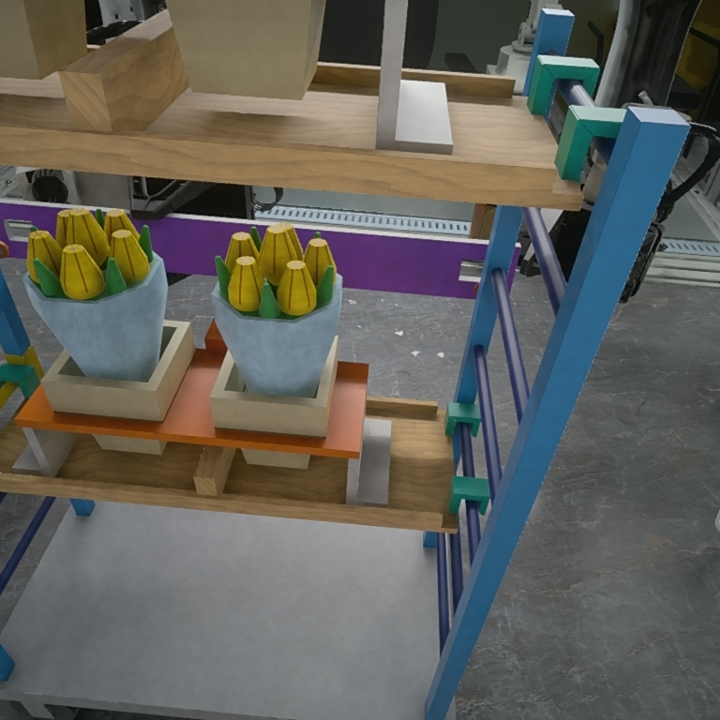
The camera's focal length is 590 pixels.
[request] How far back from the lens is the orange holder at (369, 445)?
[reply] 12.2 inches
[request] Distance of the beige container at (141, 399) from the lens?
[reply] 10.0 inches
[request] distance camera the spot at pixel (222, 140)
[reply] 5.6 inches
